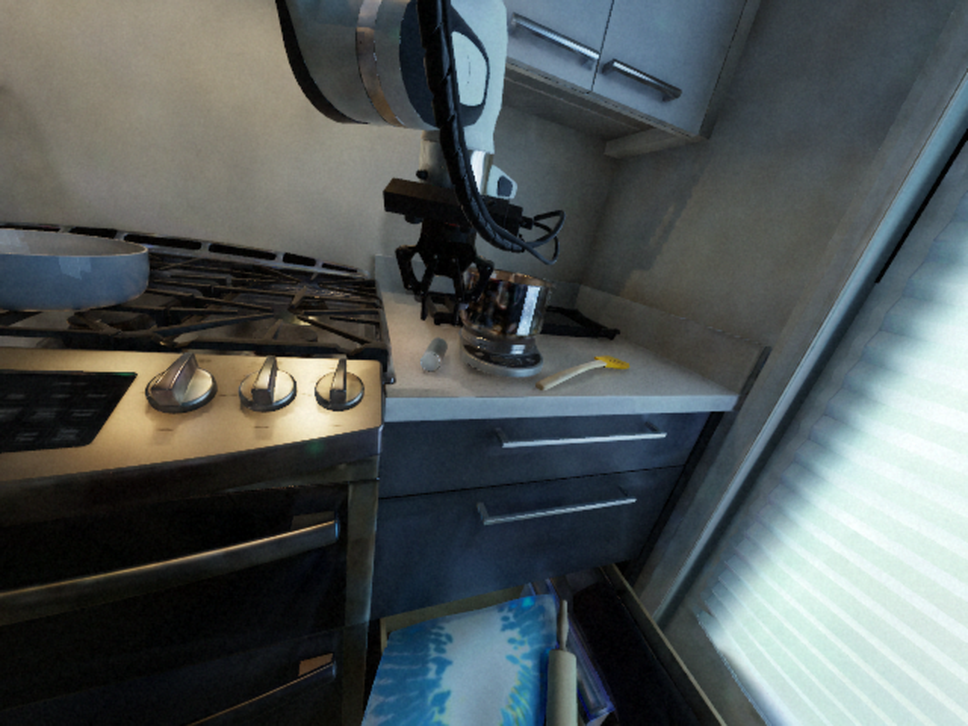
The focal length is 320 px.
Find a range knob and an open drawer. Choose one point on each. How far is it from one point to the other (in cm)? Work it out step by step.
Range knob: at (265, 397), depth: about 31.1 cm
Open drawer: at (663, 649), depth: about 74.3 cm
Offset across the image: about 88.6 cm
Depth offset = 74.3 - 31.1 = 43.2 cm
Straight-line distance = sqrt(offset across the image^2 + depth offset^2) = sqrt(88.6^2 + 43.2^2) = 98.6 cm
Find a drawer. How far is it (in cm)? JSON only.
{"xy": [428, 527], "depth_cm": 56.9}
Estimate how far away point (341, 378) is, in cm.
33.9
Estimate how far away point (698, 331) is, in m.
0.749
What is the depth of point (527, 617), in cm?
75.1
